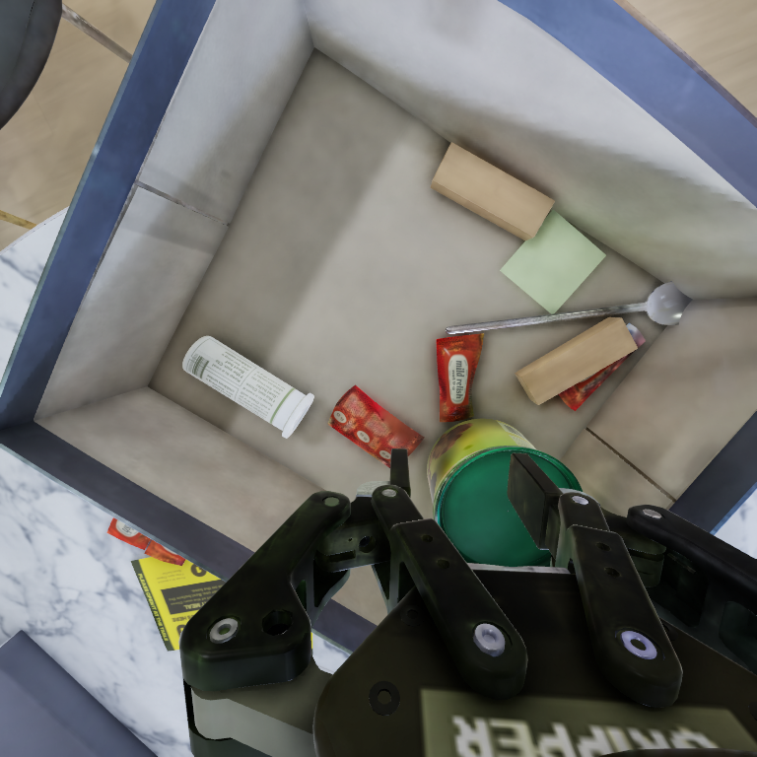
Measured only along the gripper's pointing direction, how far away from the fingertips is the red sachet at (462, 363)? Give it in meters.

0.102 meters more.

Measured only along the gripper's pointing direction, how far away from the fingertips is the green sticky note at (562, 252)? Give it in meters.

0.111 meters more.

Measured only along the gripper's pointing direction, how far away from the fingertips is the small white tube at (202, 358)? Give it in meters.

0.084 meters more.

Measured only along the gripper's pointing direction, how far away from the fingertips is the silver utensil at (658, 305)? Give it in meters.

0.111 meters more.

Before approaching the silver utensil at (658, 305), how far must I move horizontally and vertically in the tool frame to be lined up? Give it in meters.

Move 0.156 meters to the right and 0.072 meters up.

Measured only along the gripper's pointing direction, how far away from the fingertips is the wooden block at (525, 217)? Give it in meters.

0.098 meters more.

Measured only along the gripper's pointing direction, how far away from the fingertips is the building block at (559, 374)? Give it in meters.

0.097 meters more.

